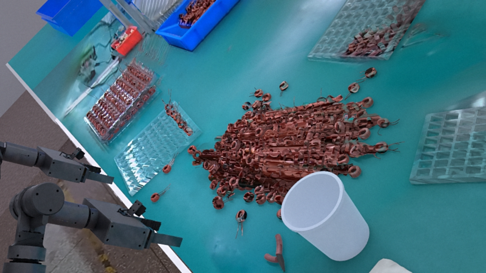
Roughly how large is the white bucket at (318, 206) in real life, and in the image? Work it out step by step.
Real size ≈ 17.5 cm
Opposite edges: (294, 184), (361, 250)
Apparent size = √((361 − 294)² + (250 − 184)²) = 94 px
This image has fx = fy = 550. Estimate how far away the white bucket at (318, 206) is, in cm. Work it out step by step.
Distance from the camera = focal length × real size ÷ apparent size = 550 × 17.5 ÷ 94 = 102.4 cm
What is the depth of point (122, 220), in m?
1.054
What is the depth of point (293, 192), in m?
1.049
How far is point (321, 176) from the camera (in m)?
1.033
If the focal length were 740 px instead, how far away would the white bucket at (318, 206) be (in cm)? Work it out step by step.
Distance from the camera = focal length × real size ÷ apparent size = 740 × 17.5 ÷ 94 = 137.8 cm
